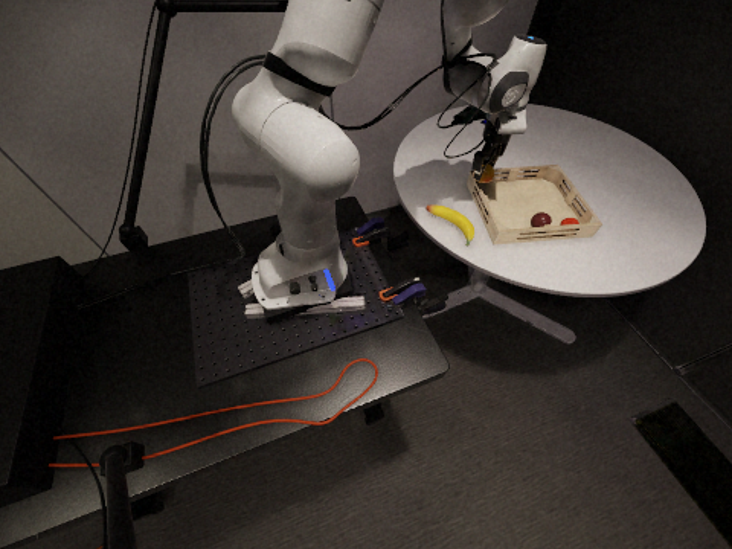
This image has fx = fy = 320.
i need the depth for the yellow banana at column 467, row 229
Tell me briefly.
945mm, roughly.
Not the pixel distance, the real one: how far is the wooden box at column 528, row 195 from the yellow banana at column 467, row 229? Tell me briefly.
Around 297mm.
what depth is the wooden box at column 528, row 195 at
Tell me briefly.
The depth is 1072mm.
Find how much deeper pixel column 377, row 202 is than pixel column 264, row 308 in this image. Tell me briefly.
Roughly 1328mm farther from the camera.
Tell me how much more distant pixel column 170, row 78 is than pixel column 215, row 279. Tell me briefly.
It's 368mm deeper.
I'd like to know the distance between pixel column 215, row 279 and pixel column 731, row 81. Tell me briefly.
~1691mm
